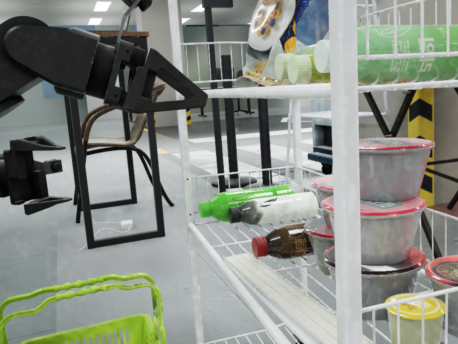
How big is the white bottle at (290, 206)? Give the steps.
Physical size ≈ 16.2 cm
Edges: (240, 214), (318, 203)
Size in pixels = √((318 - 240)² + (214 - 203)²) = 79 px
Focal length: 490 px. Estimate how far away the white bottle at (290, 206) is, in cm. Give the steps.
Distance = focal length · physical size / size in pixels = 490 · 16.2 / 79 = 100.5 cm
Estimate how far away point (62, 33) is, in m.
0.478
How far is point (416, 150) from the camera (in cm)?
54.5
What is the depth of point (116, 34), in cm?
204.4
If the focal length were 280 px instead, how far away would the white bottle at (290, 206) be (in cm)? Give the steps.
Distance = focal length · physical size / size in pixels = 280 · 16.2 / 79 = 57.4 cm
